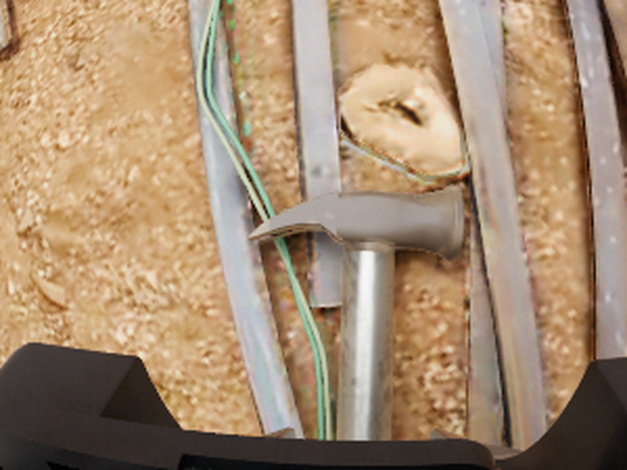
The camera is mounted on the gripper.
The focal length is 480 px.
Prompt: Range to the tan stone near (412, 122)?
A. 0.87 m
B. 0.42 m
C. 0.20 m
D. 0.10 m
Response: C. 0.20 m

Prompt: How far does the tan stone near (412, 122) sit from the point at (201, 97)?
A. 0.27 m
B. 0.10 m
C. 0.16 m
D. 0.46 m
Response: B. 0.10 m

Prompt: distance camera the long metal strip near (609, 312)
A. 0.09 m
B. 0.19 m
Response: B. 0.19 m

